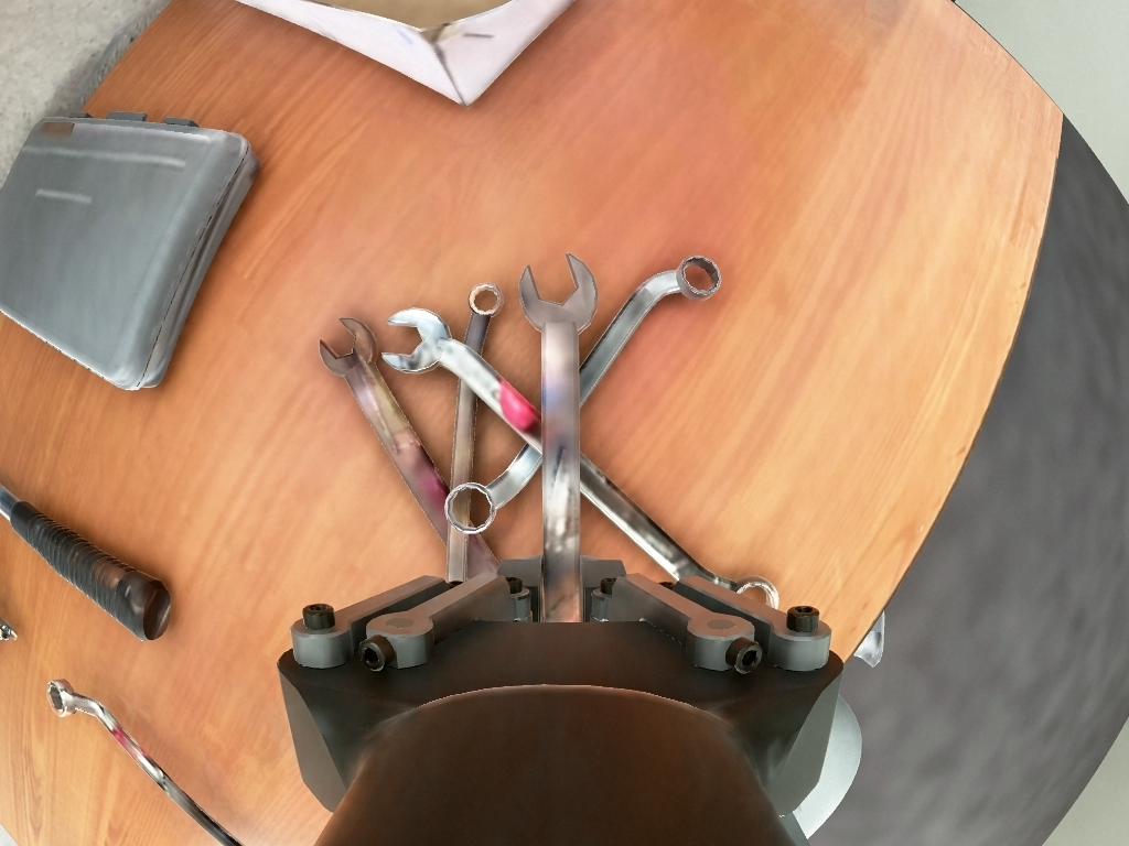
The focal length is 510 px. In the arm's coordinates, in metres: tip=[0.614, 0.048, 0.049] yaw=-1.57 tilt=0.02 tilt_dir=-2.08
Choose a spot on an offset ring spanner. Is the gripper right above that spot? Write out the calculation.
Offset ring spanner: at (603, 349)
Where the gripper would land: (562, 556)
Gap right in the picture ≈ 0.016 m
Gap up in the picture ≈ 0.083 m
Picture right, in the arm's axes = (cos(yaw), sin(yaw)) = (cos(-1.57), sin(-1.57)) = (0.001, -1.000)
Picture up, in the arm's axes = (-sin(yaw), cos(yaw)) = (1.000, 0.001)
Move = gap right · picture right + gap up · picture up = 0.016 · (0.001, -1.000) + 0.083 · (1.000, 0.001) = (0.083, -0.016) m
Target = tip + move = (0.614, 0.048) + (0.083, -0.016) = (0.697, 0.032) m
Distance to move = √(0.083² + (-0.016)²) = 0.085 m
Lined up (within 0.02 m)? 0.085 ≥ 0.02, so no
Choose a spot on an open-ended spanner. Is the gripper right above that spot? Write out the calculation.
Open-ended spanner: at (361, 364)
Where the gripper would land: (562, 556)
Gap right in the picture ≈ -0.081 m
Gap up in the picture ≈ 0.078 m
Picture right, in the arm's axes = (cos(yaw), sin(yaw)) = (cos(-1.57), sin(-1.57)) = (0.001, -1.000)
Picture up, in the arm's axes = (-sin(yaw), cos(yaw)) = (1.000, 0.001)
Move = gap right · picture right + gap up · picture up = -0.081 · (0.001, -1.000) + 0.078 · (1.000, 0.001) = (0.078, 0.081) m
Target = tip + move = (0.614, 0.048) + (0.078, 0.081) = (0.692, 0.129) m
Distance to move = √(0.078² + 0.081²) = 0.112 m
Lined up (within 0.02 m)? 0.112 ≥ 0.02, so no
